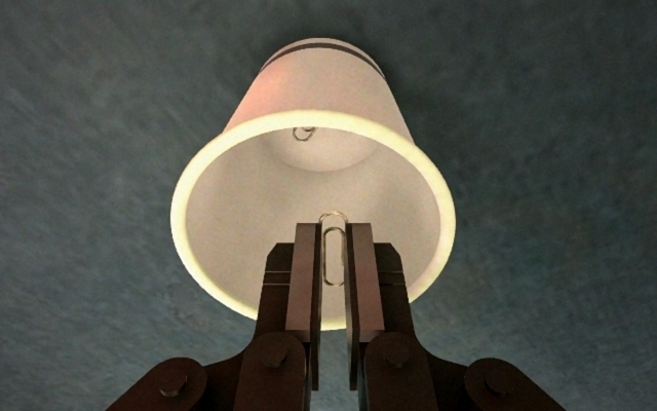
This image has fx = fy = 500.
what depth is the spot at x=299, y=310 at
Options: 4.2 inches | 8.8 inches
4.2 inches
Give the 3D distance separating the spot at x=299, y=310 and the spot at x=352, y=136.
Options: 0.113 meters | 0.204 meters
0.113 meters
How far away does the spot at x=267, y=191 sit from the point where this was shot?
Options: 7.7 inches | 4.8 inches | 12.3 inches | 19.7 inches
7.7 inches
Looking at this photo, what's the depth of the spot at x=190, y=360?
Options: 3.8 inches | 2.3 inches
3.8 inches
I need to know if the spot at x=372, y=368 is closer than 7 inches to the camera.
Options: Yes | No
Yes
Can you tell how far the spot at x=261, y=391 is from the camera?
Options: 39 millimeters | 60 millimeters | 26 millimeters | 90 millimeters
90 millimeters
